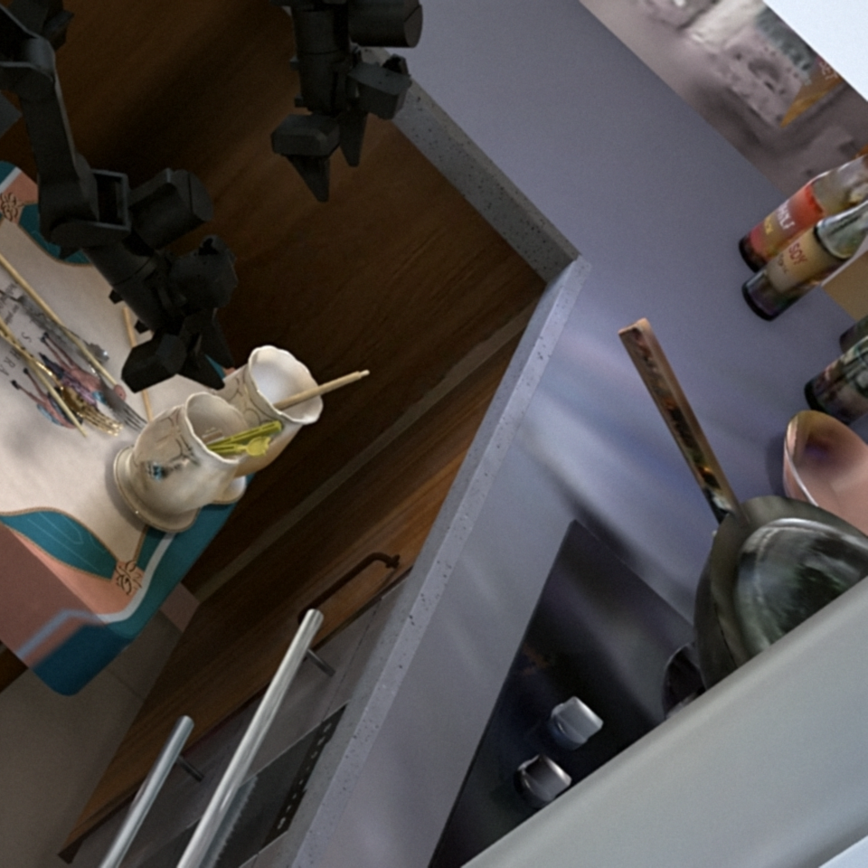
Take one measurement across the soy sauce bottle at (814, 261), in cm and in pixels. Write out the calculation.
Physical size ~ 5.5 cm
Edge pixels: (797, 239), (827, 277)
Size in the image = sqrt((827 - 797)**2 + (277 - 239)**2) = 48 px
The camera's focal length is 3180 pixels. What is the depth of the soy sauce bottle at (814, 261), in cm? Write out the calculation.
Depth = focal length * physical size / size in the image = 3180 * 5.5 / 48 = 364.4 cm
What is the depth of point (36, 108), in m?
2.904
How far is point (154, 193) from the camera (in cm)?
301.5
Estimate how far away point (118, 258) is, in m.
3.054
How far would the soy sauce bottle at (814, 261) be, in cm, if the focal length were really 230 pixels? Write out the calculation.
Depth = focal length * physical size / size in the image = 230 * 5.5 / 48 = 26.4 cm
